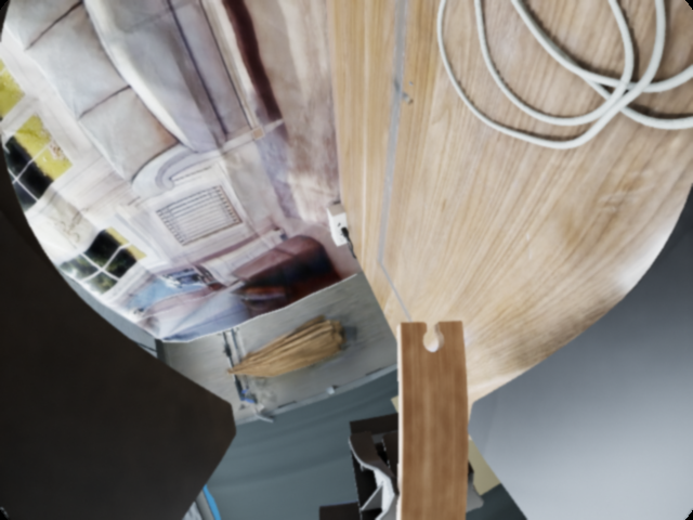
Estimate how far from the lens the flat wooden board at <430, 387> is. 148 mm
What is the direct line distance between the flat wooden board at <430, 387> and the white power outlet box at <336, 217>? 758 mm
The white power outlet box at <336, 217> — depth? 875 mm
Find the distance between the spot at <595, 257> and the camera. 155 mm
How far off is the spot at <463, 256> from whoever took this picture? 338 mm
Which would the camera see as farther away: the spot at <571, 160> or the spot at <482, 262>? The spot at <482, 262>
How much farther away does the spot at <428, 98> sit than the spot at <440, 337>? 115 mm
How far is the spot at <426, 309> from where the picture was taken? 522 mm
